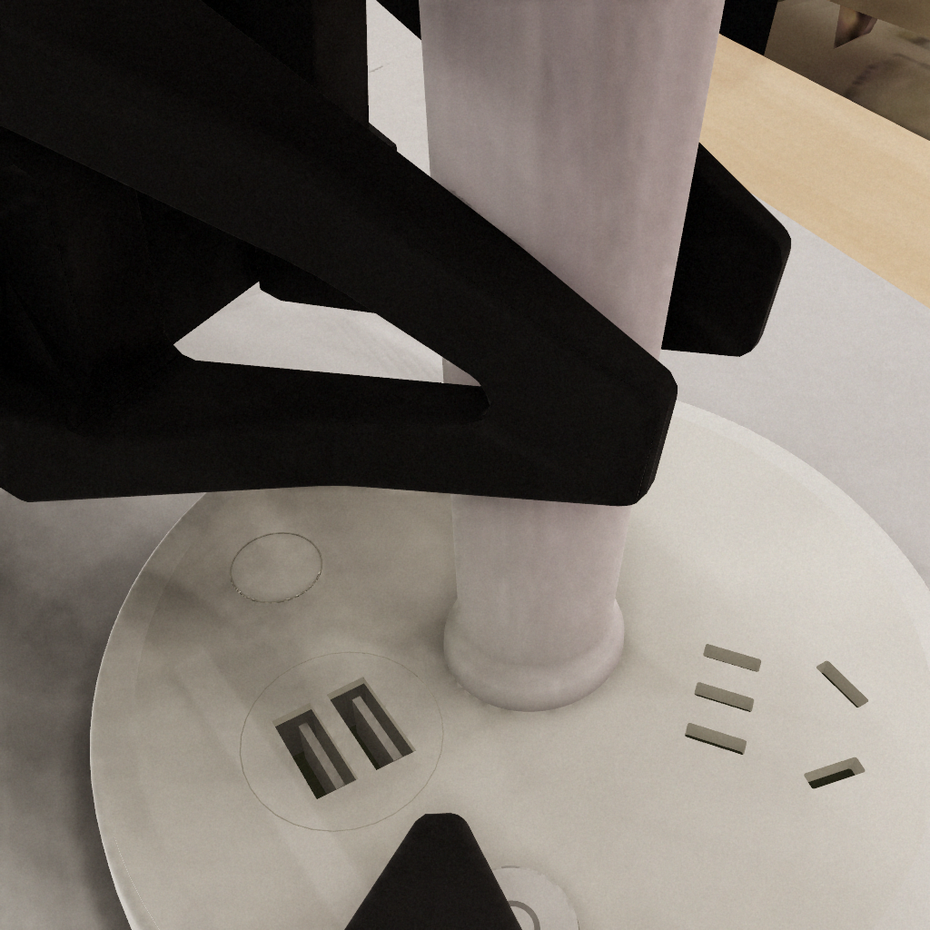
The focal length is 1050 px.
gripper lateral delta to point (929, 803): 0.058 metres right.
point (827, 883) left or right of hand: Right.
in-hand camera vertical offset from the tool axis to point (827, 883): 0.011 metres down.
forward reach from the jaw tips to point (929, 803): 0.019 metres.
